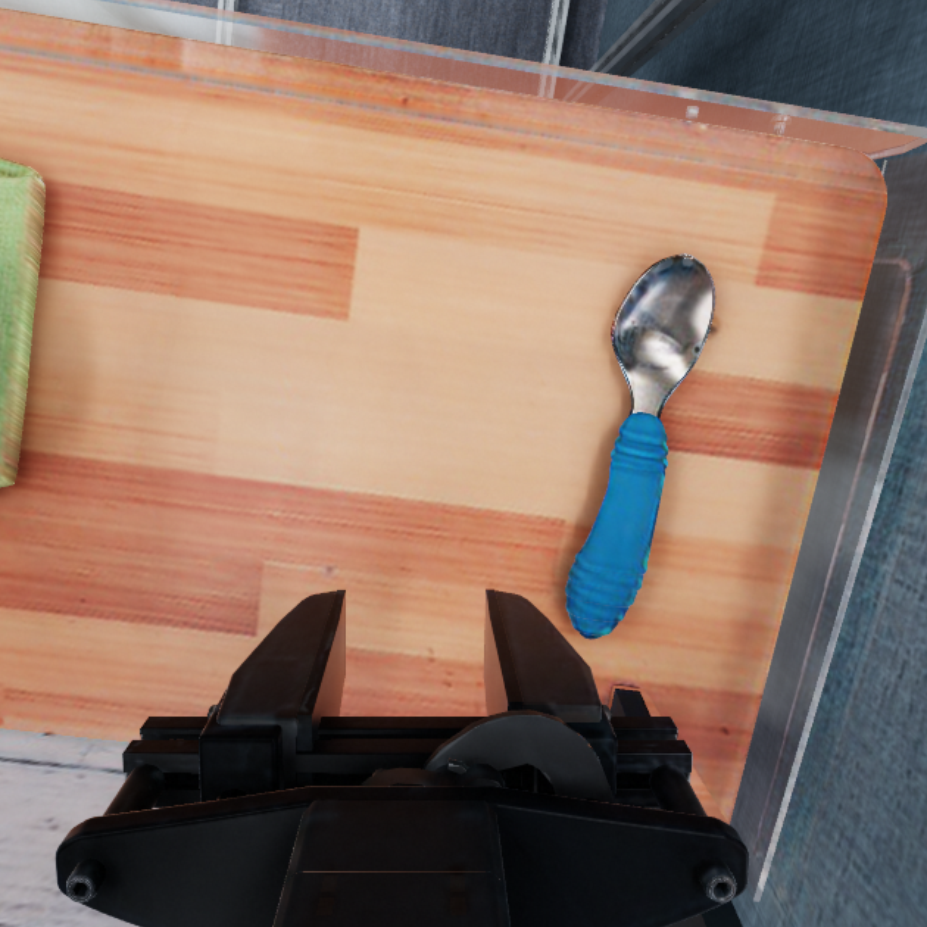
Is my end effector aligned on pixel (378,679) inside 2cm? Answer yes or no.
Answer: No
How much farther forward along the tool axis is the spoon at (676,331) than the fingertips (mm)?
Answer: ~61mm
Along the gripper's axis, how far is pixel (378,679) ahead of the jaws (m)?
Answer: ~0.073m
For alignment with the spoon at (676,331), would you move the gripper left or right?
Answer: Right
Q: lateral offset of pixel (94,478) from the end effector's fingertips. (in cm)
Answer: 11.4cm left
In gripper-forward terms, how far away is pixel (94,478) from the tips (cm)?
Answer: ~6.2cm
